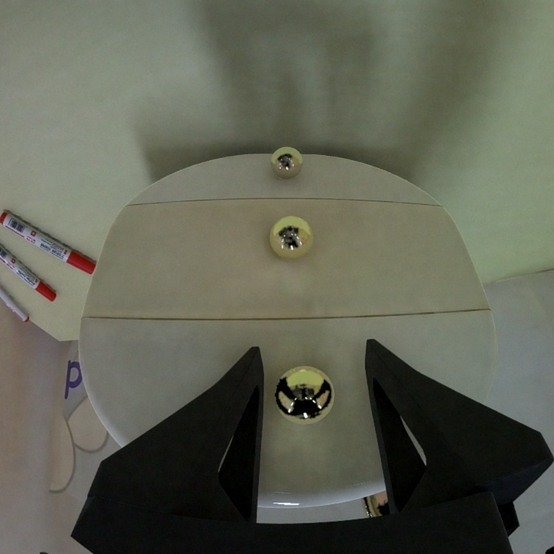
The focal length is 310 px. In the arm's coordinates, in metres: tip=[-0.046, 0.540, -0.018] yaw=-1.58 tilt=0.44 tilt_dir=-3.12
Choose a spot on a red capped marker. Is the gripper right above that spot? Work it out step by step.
Red capped marker: pixel (14, 264)
Going straight down, the gripper lands at: (304, 254)
Offset right in the image ≈ -0.385 m
Offset up in the image ≈ -0.085 m
Image right, in the arm's axes = (cos(yaw), sin(yaw)) = (cos(-1.58), sin(-1.58)) = (-0.009, -1.000)
Image up, in the arm's axes = (-sin(yaw), cos(yaw)) = (1.000, -0.009)
Move = offset right * image right + offset up * image up = -0.385 * (-0.009, -1.000) + (-0.085) * (1.000, -0.009) = (-0.082, 0.386) m
Target = tip + move = (-0.046, 0.540) + (-0.082, 0.386) = (-0.128, 0.926) m
Length of the move = sqrt((-0.082)^2 + 0.386^2) = 0.395 m
Lined up (within 0.02 m)? 0.395 >= 0.02, so no
